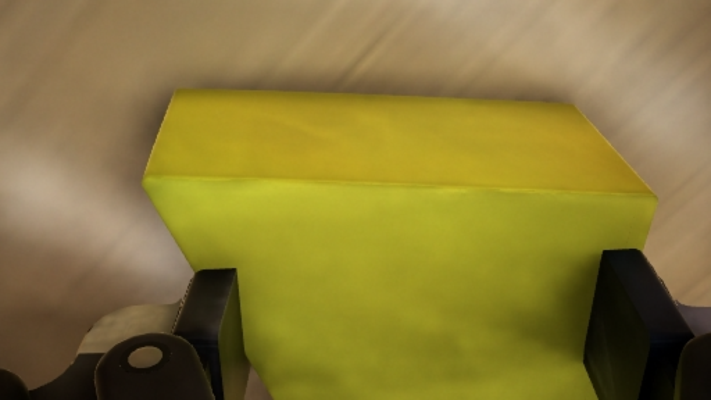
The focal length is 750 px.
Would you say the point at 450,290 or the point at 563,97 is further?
the point at 563,97

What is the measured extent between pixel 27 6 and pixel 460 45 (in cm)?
7.2

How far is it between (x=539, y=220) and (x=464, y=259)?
12 mm

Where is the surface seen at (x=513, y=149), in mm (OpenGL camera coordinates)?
(25, 8, -119)

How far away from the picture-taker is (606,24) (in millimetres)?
134

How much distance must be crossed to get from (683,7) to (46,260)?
0.415ft

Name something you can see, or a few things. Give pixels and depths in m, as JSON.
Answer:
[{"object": "yellow triangle", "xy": [479, 304], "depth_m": 0.115}]

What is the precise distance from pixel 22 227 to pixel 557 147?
9.7 cm

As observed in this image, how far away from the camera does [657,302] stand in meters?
0.10

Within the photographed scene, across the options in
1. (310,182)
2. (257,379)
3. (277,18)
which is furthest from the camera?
(257,379)

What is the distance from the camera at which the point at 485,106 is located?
0.442ft

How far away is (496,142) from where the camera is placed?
0.396ft

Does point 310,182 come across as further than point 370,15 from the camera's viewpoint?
No

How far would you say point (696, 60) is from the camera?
5.49 inches

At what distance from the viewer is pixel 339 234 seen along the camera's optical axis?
0.350 feet

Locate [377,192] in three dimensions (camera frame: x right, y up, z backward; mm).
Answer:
(3, 1, -104)

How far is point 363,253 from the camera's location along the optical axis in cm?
10.9

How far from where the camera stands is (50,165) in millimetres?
133
